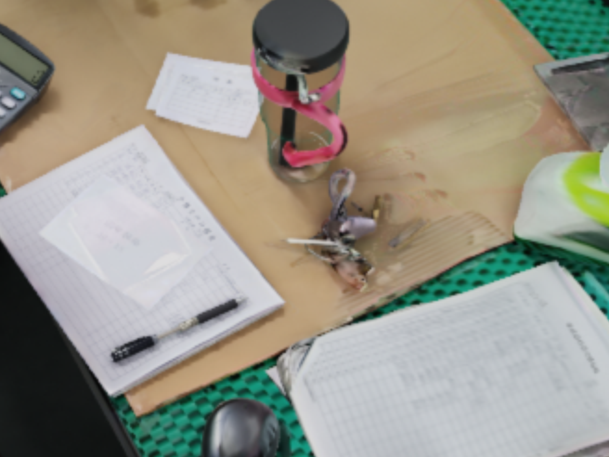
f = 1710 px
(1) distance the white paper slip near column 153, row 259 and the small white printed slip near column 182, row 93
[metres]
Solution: Around 0.22 m, point to point.
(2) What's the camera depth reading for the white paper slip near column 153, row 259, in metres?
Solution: Looks like 1.70 m.
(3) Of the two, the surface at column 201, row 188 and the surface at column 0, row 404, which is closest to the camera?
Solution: Should be the surface at column 201, row 188.
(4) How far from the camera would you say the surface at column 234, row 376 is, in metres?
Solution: About 1.63 m.
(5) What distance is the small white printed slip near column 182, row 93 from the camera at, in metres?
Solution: Looks like 1.83 m.
